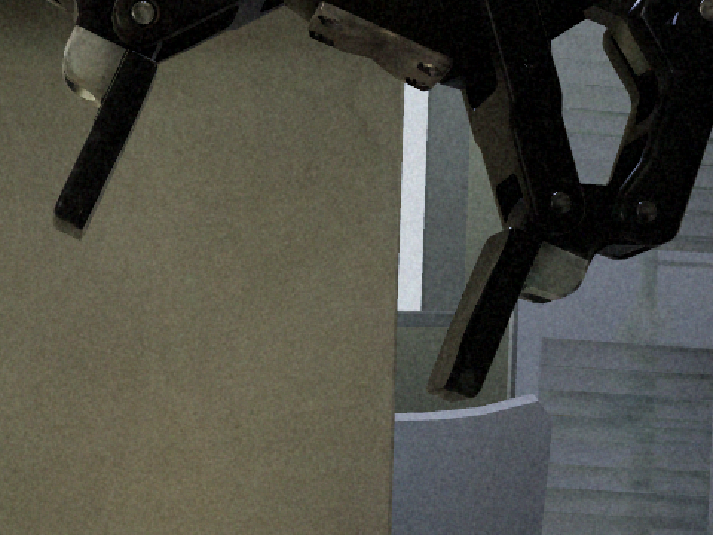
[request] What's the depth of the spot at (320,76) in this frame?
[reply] About 0.811 m.
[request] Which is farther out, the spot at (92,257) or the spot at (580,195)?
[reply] The farther one is the spot at (92,257).
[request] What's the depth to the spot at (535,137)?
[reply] 0.362 m or so.
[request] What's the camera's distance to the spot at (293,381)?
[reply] About 0.817 m.
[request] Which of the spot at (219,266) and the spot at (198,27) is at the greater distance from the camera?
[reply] I'd go with the spot at (219,266).
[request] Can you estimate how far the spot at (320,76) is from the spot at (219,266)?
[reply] ~0.101 m
